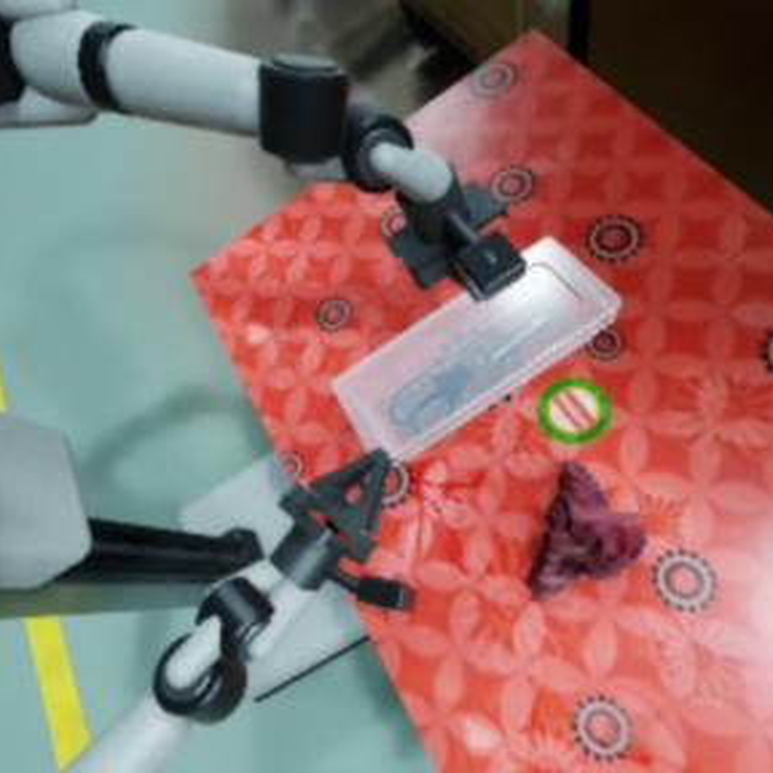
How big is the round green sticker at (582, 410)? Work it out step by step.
Physical size: about 7.6 cm
Opposite edges: (536, 410), (611, 410)
Size in pixels = 611 - 536 = 75 px
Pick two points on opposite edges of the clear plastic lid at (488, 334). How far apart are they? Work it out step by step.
Physical size: about 28.4 cm
Opposite edges: (354, 424), (587, 269)
Size in pixels = sqrt((587 - 354)^2 + (424 - 269)^2) = 280 px
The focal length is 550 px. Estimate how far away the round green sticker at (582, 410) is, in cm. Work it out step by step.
Depth = focal length * physical size / size in pixels = 550 * 7.6 / 75 = 55.7 cm
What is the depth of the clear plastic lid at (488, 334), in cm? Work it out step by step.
Depth = focal length * physical size / size in pixels = 550 * 28.4 / 280 = 55.8 cm
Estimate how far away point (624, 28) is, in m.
0.99
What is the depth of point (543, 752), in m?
0.50
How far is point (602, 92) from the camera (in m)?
0.72
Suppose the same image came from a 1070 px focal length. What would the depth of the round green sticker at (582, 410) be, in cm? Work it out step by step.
Depth = focal length * physical size / size in pixels = 1070 * 7.6 / 75 = 108.4 cm
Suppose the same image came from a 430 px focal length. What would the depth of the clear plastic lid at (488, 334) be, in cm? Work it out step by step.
Depth = focal length * physical size / size in pixels = 430 * 28.4 / 280 = 43.6 cm
